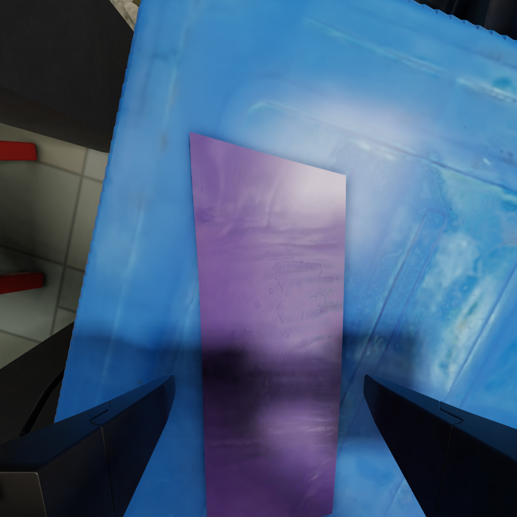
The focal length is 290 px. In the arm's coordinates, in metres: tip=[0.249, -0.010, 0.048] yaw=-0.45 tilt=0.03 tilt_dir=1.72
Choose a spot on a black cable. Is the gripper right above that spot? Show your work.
Black cable: pixel (47, 394)
Where the gripper would land: (268, 363)
Error right in the image ≈ -0.181 m
Error up in the image ≈ -0.076 m
Image right, in the arm's axes = (cos(yaw), sin(yaw)) = (cos(-0.45), sin(-0.45)) = (0.900, -0.435)
Image up, in the arm's axes = (-sin(yaw), cos(yaw)) = (0.435, 0.900)
Move = error right * image right + error up * image up = -0.181 * (0.900, -0.435) + (-0.076) * (0.435, 0.900) = (-0.196, 0.010) m
New position = tip + move = (0.249, -0.010) + (-0.196, 0.010) = (0.053, 0.000) m
Length of the move = sqrt((-0.196)^2 + 0.010^2) = 0.196 m
Lined up (within 0.02 m)? 0.196 >= 0.02, so no
